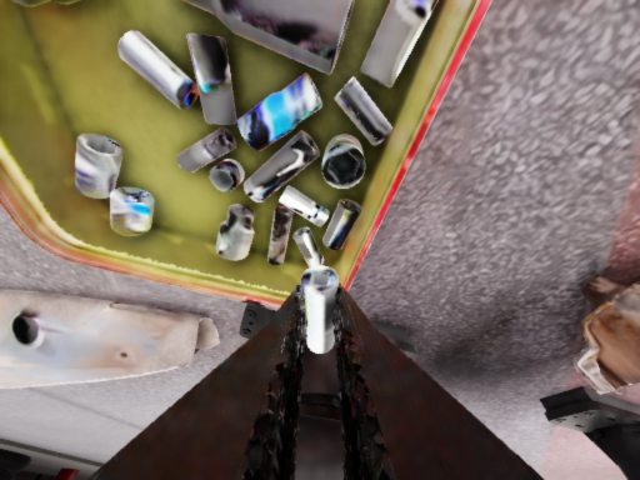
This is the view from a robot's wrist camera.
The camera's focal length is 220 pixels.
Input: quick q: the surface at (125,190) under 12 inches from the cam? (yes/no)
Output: yes
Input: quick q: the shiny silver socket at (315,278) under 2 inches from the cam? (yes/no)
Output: no
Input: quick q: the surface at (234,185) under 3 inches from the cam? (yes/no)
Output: no
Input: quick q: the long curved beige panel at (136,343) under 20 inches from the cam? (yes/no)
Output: yes
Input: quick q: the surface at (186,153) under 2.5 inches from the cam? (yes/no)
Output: no
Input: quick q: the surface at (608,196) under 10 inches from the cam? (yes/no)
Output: yes
